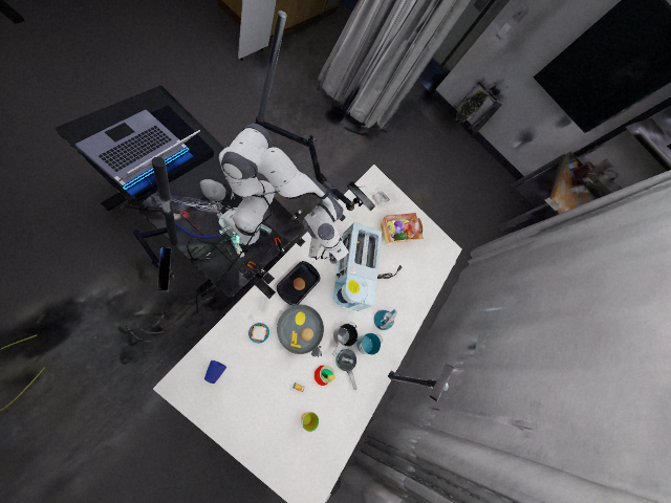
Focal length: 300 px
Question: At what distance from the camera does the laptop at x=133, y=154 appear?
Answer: That's 1.47 m.

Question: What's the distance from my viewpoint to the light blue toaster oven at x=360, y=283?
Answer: Maybe 1.54 m.

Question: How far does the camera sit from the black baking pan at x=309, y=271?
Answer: It's roughly 1.68 m from the lens.

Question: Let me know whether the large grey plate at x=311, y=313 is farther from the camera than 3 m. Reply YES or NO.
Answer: NO.

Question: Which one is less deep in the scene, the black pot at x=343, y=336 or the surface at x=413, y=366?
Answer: the black pot at x=343, y=336

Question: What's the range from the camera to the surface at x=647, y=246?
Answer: The depth is 1.58 m.

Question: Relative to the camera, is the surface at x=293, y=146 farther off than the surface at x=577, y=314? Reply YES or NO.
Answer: YES.

